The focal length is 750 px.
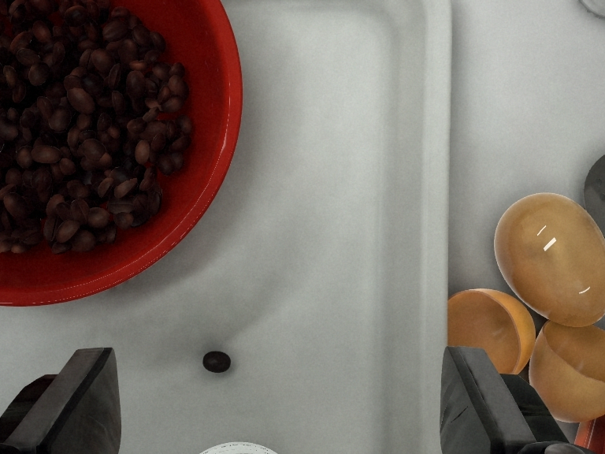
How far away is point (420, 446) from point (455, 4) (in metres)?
0.21

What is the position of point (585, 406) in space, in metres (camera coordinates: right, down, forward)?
(0.121, 0.076, 0.321)

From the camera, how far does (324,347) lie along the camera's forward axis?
34.5cm

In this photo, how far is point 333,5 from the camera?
35.8cm

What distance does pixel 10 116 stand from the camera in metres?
0.32

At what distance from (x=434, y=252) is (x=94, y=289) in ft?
0.47

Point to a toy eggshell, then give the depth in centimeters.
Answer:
(552, 254), 31.9 centimeters

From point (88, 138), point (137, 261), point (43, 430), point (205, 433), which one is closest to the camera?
point (43, 430)

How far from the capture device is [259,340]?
342mm

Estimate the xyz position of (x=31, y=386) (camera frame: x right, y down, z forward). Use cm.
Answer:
(-4.7, 2.8, 13.2)

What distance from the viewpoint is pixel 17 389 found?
13.03 inches

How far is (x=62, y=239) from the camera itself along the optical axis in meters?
0.30

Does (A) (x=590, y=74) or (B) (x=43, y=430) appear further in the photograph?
(A) (x=590, y=74)

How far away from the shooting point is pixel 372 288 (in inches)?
13.74

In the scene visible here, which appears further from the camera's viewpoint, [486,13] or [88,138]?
[486,13]

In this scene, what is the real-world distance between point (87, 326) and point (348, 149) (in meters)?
0.14

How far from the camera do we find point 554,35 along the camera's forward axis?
14.72 inches

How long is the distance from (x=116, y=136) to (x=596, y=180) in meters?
0.23
